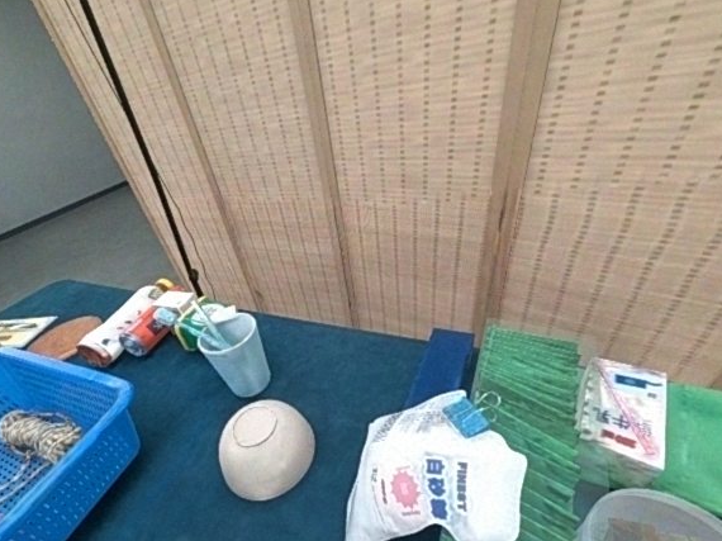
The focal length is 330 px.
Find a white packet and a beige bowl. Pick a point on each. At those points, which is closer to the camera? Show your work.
White packet: pixel (404, 450), depth: about 27.1 cm
Beige bowl: pixel (274, 451), depth: about 35.1 cm
Compare the depths: 27.1 < 35.1
Answer: white packet
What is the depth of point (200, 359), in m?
0.568
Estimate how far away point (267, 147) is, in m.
1.049
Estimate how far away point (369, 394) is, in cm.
44.5
